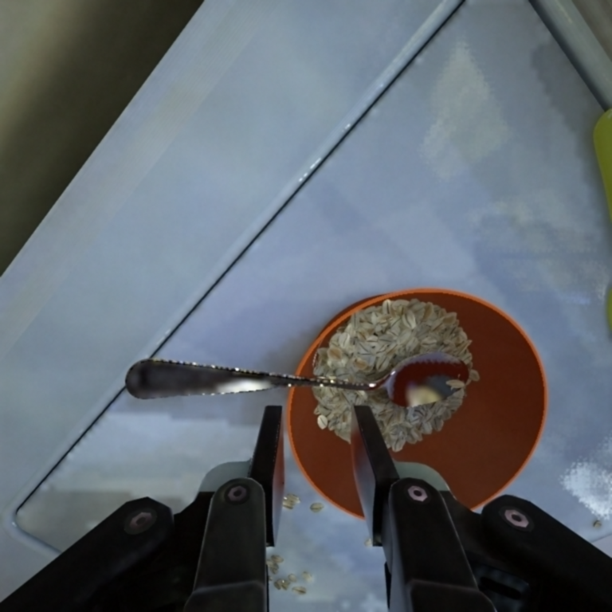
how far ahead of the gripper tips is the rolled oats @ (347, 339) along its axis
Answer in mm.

about 47 mm

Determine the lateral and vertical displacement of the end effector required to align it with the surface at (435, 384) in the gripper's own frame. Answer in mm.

71 mm to the right, then 13 mm down

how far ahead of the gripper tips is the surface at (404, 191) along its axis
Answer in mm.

about 72 mm

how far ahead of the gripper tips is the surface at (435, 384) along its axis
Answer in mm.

about 61 mm

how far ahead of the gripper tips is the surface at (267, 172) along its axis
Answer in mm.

about 71 mm

